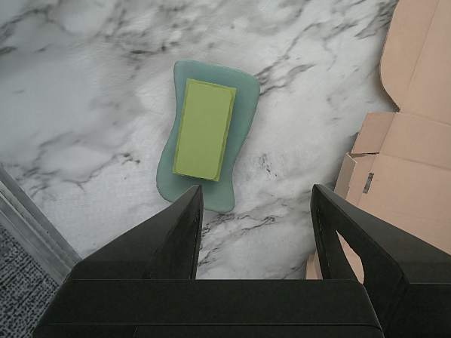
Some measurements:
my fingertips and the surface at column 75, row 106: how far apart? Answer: 17.1 centimeters.
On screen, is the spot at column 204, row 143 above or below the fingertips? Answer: Above.
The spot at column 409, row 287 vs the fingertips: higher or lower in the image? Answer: Lower.
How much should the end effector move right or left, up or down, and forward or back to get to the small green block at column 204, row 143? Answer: Left: 3.2 centimeters, up: 0.3 centimeters, forward: 5.1 centimeters.
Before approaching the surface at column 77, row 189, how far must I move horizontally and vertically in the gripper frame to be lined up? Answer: Left: 14.4 centimeters, down: 5.7 centimeters.
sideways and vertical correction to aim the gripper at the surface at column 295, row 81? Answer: Right: 3.6 centimeters, up: 2.3 centimeters.
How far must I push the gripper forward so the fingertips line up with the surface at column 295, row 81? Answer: 12.0 centimeters.
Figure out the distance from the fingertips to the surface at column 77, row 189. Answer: 17.5 centimeters.
